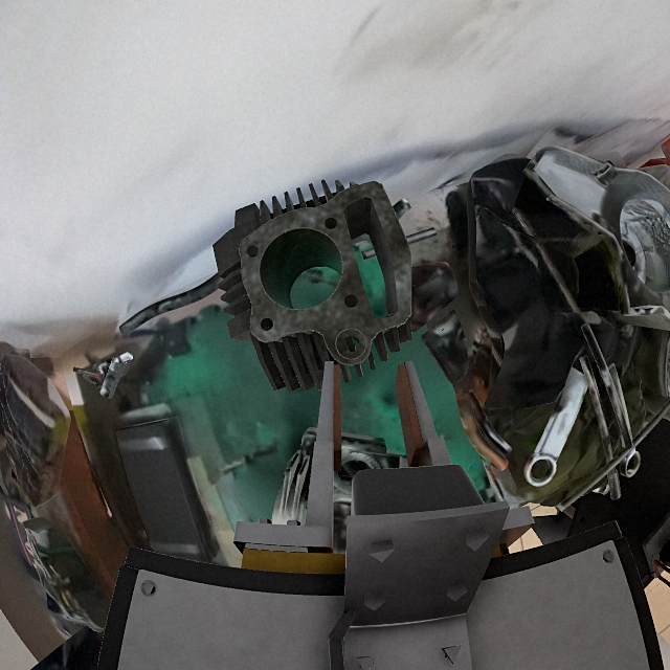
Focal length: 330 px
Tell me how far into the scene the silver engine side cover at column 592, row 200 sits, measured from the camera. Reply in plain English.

Around 19.6 cm.

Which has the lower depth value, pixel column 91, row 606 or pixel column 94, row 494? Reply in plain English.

Pixel column 91, row 606, I think.

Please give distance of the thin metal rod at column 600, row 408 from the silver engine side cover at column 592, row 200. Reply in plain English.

About 18.4 cm apart.

